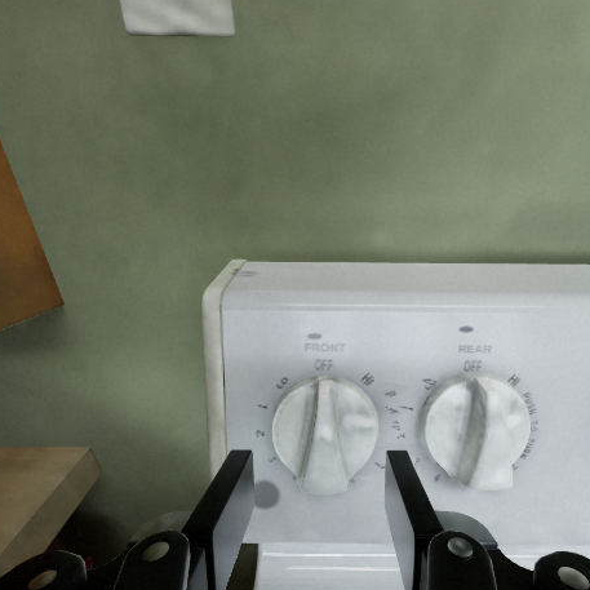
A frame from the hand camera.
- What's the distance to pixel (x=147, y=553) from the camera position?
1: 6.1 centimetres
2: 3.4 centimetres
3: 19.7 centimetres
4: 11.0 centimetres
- 1
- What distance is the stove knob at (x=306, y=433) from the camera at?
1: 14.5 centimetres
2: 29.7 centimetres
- 1
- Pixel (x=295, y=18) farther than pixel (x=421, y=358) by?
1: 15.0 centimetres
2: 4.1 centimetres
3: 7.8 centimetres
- 3
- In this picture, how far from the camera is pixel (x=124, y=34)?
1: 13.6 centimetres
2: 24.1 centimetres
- 2
